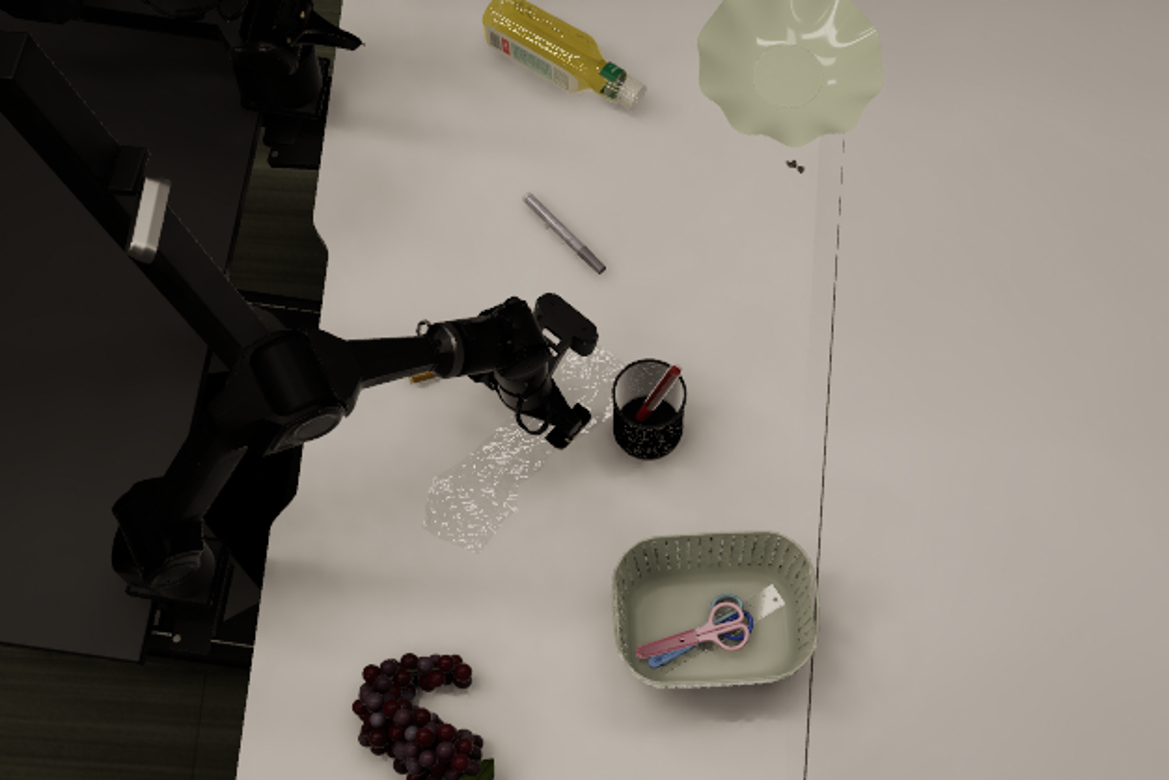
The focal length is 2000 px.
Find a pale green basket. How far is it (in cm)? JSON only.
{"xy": [653, 614], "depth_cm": 224.7}
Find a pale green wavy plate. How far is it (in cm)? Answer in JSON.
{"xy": [800, 97], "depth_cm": 244.6}
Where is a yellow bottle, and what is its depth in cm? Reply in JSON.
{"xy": [565, 51], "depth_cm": 237.4}
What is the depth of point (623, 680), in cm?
222.6
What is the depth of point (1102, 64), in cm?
248.3
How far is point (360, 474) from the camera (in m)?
2.286
